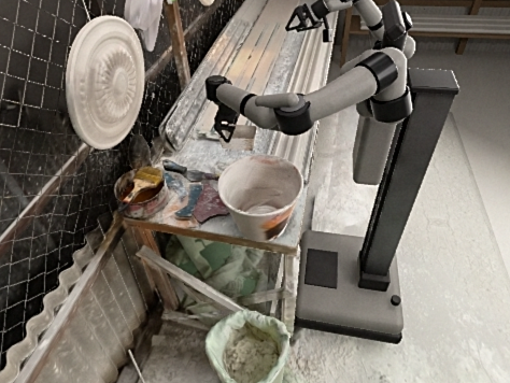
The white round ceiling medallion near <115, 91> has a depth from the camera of 113 cm.
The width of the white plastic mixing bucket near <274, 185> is 25 cm.
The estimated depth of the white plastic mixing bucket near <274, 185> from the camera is 124 cm.
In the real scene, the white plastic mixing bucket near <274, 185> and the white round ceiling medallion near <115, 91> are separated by 59 cm, point to point.
